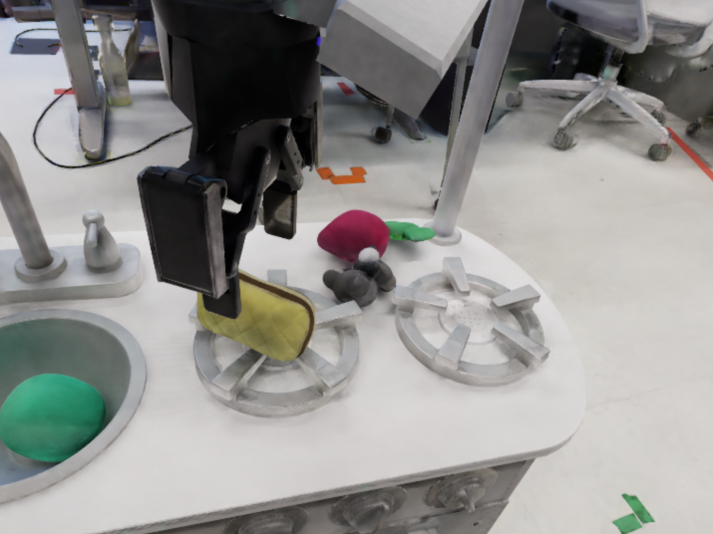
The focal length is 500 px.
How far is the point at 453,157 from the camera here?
49.9 cm

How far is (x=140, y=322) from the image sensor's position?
1.345ft

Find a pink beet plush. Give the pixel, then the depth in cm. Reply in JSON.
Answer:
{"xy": [357, 228], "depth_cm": 47.6}

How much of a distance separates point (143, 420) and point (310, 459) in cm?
11.9

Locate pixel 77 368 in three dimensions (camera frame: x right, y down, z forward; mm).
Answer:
(-234, 86, 414)

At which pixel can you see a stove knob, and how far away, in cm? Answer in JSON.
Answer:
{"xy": [273, 531], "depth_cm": 32.9}

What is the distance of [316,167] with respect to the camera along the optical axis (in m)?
0.339

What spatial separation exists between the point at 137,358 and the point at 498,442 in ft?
0.912

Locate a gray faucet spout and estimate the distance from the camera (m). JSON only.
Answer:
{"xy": [4, 167], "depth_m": 0.358}

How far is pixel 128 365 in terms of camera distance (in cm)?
38.4

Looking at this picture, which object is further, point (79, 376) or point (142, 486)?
point (79, 376)

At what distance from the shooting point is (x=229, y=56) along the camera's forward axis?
0.669ft

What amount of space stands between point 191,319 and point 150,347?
4.1 centimetres

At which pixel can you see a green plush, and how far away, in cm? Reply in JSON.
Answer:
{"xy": [55, 413], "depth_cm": 34.2}

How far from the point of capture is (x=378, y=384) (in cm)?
38.9

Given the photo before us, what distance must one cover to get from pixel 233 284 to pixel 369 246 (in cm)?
20.5

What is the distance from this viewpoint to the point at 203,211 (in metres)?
0.210

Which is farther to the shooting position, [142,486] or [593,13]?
[593,13]

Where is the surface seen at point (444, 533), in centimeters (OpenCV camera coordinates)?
(7.8, 23.7, 43.3)

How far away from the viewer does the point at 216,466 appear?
1.051ft

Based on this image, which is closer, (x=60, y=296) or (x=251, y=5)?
(x=251, y=5)
